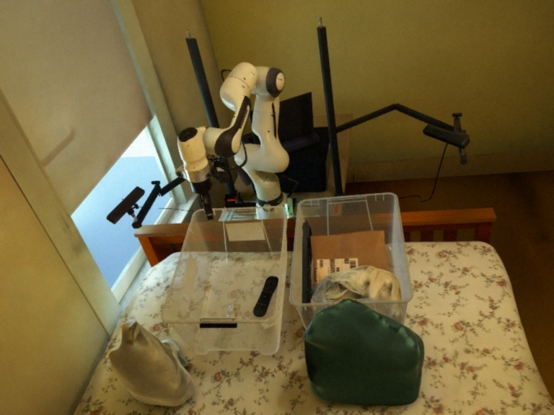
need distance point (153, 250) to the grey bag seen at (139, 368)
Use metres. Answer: 0.90 m
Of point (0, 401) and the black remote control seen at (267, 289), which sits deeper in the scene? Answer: the black remote control seen at (267, 289)
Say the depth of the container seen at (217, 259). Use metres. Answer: 2.07 m
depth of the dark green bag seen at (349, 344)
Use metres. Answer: 1.35 m
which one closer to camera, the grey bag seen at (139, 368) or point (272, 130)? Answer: the grey bag seen at (139, 368)
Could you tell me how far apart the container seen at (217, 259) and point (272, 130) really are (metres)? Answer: 0.61 m
